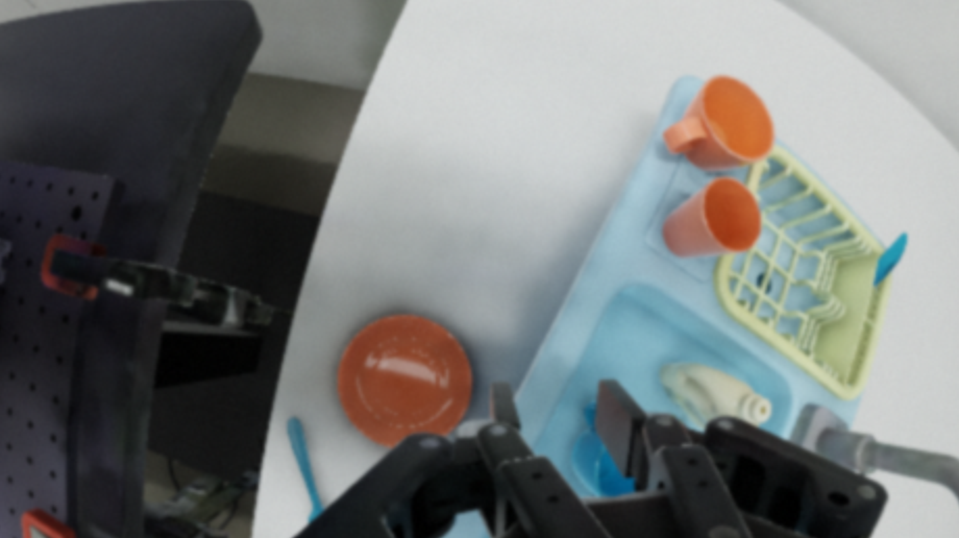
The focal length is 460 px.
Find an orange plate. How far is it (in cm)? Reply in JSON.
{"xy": [376, 374], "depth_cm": 33.1}
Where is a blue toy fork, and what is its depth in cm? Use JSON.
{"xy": [299, 449], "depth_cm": 32.0}
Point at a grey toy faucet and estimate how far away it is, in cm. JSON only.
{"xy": [859, 453], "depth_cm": 21.3}
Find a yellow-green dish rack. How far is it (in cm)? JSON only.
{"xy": [845, 343], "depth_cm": 28.4}
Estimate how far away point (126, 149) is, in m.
0.216
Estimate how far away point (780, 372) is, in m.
0.270
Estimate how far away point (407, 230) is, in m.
0.345
